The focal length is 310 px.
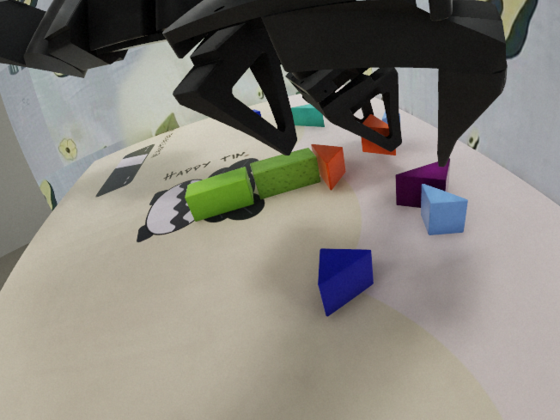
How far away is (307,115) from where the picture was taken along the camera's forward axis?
0.438 meters

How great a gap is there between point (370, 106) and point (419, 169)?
11.5cm

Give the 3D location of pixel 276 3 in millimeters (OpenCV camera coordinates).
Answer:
(-4, -60, 77)

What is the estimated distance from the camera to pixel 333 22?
0.077m

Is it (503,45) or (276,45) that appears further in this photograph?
(276,45)

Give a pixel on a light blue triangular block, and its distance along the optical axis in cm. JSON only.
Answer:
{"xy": [441, 217], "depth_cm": 18.9}

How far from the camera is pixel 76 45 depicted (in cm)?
24.3

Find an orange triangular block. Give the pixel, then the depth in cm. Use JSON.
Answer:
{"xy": [334, 165], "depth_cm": 27.8}

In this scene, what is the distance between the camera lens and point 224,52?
13.1 cm

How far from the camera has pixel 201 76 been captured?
13.1 centimetres

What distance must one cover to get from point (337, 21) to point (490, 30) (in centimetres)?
4.3

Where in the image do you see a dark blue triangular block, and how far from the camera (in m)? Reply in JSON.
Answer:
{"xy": [343, 271], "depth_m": 0.157}

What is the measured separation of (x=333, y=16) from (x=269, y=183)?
8.50 inches

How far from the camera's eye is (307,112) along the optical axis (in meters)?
0.434

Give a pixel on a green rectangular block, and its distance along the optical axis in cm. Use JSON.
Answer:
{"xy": [275, 179], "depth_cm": 28.7}

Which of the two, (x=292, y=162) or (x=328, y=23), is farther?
(x=292, y=162)

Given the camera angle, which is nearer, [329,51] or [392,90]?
[329,51]

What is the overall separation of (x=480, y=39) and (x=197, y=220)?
0.879 ft

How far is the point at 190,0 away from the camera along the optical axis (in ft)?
0.608

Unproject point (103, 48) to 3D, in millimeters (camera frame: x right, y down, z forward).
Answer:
(-183, -160, 253)

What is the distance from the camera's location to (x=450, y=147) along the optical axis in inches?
4.49
